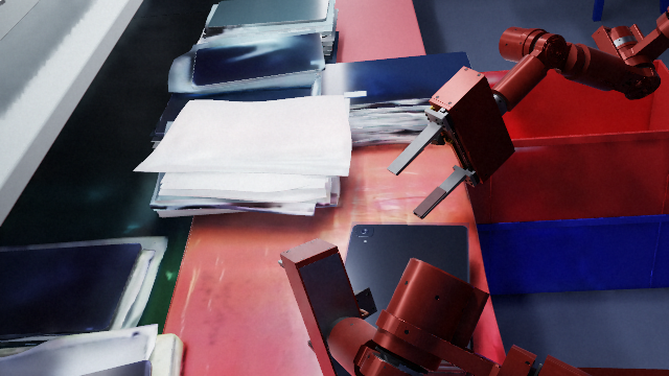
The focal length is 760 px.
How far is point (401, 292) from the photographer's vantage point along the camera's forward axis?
56.2 cm

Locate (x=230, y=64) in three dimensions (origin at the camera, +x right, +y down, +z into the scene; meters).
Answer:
(-0.210, -0.250, 1.531)

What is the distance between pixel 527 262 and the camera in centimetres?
205.7

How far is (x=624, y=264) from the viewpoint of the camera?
6.710 ft

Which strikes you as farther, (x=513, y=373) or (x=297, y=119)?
(x=297, y=119)

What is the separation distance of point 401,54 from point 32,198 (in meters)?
0.85

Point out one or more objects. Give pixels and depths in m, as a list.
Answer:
- navy-blue rectangular slab (295, 61): 1.510 m
- white sheet (200, 180): 1.170 m

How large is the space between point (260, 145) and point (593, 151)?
3.271 feet

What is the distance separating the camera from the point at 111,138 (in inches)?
62.39

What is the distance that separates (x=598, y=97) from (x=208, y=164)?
4.675 feet

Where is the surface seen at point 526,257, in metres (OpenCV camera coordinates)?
(0.519, 0.188, 2.048)

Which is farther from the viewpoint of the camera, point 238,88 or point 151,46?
point 151,46

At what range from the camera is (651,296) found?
206.1 centimetres

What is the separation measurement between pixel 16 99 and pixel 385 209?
66.6 cm

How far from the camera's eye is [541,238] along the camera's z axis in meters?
2.01

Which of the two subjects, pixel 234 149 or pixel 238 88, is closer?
pixel 234 149

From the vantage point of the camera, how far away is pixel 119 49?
2.01m

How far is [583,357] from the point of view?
1.90 m
